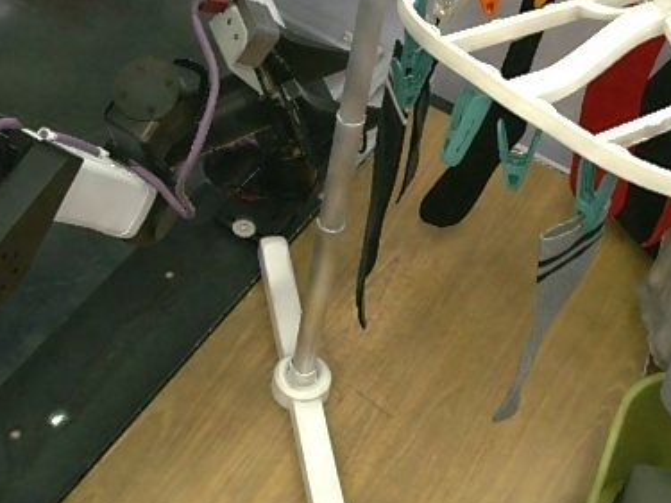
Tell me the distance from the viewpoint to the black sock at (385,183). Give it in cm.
Approximately 110.6 cm
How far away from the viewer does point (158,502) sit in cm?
Approximately 116.1 cm
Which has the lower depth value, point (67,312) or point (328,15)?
Point (67,312)
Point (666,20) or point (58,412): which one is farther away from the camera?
Point (58,412)
